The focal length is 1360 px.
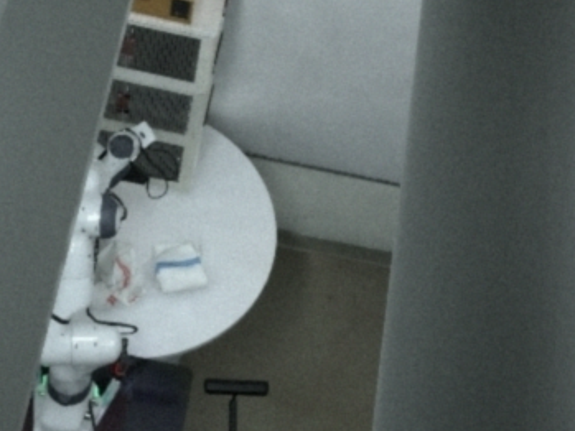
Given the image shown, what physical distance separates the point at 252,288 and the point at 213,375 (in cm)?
74.4

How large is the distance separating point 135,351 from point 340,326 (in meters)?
1.178

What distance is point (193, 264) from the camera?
4098 mm

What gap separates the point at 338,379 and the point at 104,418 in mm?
1308

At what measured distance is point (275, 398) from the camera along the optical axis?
478.0 centimetres

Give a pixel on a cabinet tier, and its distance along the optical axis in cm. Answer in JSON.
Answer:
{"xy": [183, 73], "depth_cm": 376.6}

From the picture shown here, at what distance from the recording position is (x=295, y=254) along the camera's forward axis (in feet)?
16.710

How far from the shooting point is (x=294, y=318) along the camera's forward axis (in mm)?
4954

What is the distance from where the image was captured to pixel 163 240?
164.57 inches

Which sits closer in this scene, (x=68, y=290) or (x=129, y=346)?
(x=68, y=290)

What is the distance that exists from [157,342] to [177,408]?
265mm

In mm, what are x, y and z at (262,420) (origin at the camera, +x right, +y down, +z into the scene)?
(-86, 716, 4730)

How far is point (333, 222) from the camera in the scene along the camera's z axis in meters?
4.924

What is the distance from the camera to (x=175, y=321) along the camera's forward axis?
4046mm

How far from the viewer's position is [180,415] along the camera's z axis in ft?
12.471

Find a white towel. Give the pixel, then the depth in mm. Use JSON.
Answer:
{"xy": [111, 280], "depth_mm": 3937}

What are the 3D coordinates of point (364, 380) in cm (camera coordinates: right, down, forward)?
(27.7, 59.4, 487.2)

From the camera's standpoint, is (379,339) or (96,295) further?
(379,339)
